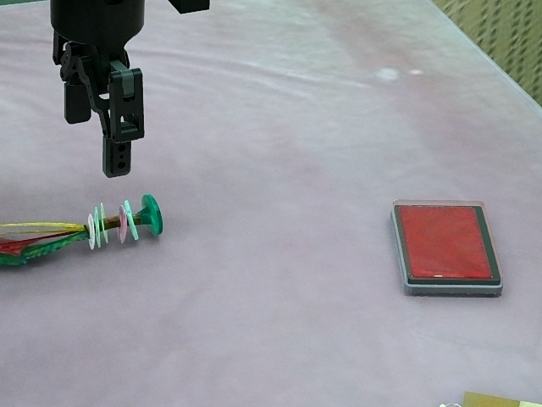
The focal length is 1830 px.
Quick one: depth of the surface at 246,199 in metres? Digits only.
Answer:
1.68
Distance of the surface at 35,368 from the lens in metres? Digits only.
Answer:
1.46
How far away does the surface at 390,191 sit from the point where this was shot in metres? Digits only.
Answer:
1.71
